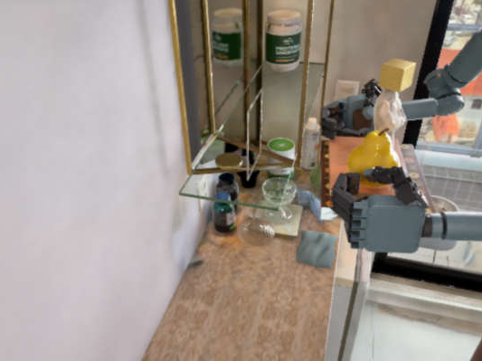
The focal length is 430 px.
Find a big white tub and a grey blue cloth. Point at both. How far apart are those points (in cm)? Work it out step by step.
Big white tub: pixel (282, 42), depth ~ 146.7 cm
Grey blue cloth: pixel (307, 253), depth ~ 129.4 cm
Gap across the image ~ 70.1 cm
Depth gap = 146.7 - 129.4 = 17.3 cm
Distance = sqrt(gap across the image**2 + depth gap**2) = sqrt(70.1**2 + 17.3**2) = 72.2 cm
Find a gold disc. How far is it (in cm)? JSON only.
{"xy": [229, 163], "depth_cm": 104.2}
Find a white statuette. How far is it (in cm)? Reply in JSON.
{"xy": [390, 78], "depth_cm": 81.3}
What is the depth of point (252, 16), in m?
1.466
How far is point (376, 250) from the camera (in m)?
0.760
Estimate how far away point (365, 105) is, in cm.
97.0
